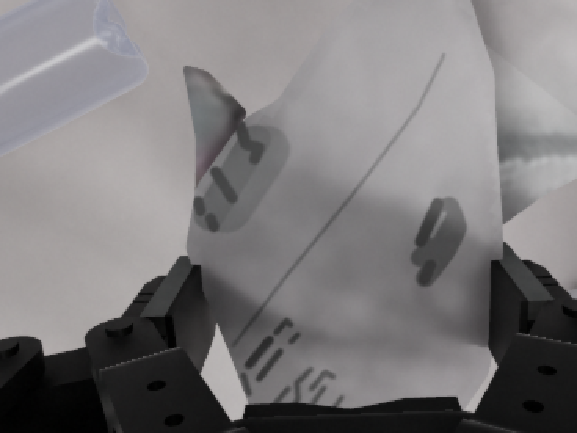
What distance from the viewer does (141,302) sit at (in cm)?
13.7

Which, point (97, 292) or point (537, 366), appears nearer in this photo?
point (537, 366)

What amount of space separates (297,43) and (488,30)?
25.0 cm

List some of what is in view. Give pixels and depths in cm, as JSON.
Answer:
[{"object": "crumpled white wrapper", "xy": [303, 196], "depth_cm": 13.3}]

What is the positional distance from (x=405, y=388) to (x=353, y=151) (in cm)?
5.7

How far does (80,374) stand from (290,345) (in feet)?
0.165

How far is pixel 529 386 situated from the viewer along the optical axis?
3.03 inches

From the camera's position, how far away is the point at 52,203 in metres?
0.368

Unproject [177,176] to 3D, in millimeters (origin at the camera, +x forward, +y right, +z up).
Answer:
(371, -67, 24)

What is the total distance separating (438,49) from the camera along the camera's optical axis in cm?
12.4

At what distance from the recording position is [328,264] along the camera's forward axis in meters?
0.135

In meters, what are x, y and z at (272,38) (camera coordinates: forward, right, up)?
(0.368, -0.010, 0.109)

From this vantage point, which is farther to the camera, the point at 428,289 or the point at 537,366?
the point at 428,289

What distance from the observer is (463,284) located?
0.444 feet

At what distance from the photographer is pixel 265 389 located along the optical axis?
0.480ft

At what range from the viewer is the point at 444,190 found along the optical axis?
12.9cm

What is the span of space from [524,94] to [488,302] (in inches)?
1.89

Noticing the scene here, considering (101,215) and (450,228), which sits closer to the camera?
(450,228)
